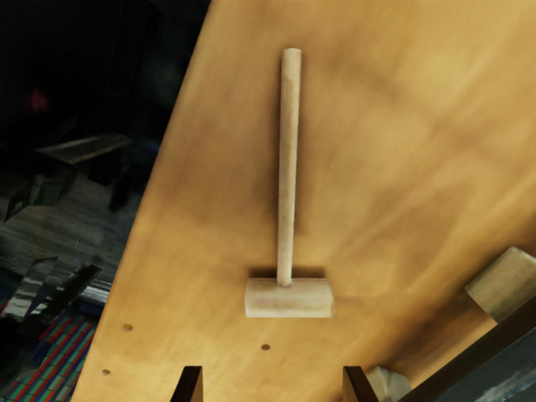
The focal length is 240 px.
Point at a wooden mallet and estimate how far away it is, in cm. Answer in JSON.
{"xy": [267, 301], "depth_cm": 17.1}
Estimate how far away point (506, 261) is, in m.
0.181
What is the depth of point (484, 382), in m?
0.165
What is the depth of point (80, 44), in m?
0.250
